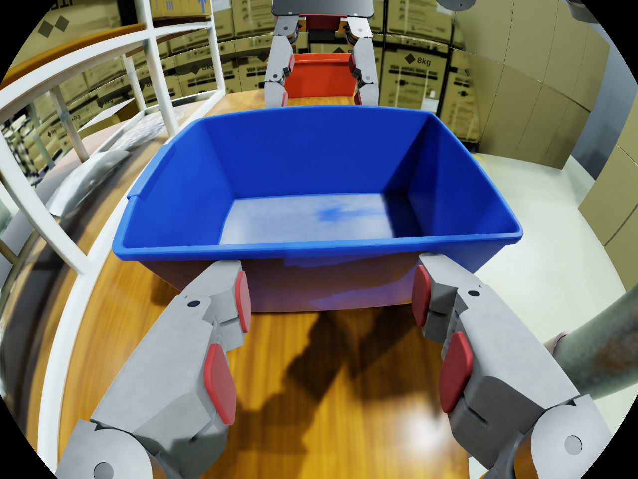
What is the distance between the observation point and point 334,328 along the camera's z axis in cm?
25.5

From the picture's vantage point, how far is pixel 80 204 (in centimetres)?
42.4

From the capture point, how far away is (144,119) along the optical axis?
0.754 m

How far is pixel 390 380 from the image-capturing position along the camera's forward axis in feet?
0.703

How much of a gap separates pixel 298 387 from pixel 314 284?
115mm

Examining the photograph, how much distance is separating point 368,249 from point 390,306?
158mm

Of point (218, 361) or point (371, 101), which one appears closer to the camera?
point (218, 361)

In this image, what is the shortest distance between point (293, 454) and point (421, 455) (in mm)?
126

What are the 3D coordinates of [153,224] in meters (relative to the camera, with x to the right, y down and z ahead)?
(-0.153, -0.014, 0.190)

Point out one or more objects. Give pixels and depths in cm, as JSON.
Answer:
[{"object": "blue plastic bin", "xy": [385, 197], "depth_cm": 36.3}]

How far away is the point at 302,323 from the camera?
25.9cm

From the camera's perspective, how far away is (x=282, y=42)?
0.246 metres

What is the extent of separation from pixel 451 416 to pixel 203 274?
0.447 feet

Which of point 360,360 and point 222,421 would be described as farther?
point 360,360

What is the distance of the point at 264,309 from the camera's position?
0.799ft

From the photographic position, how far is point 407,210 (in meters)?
0.346

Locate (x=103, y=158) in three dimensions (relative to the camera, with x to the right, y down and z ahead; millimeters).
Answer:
(-671, -251, 520)

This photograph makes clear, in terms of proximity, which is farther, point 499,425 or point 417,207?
point 417,207
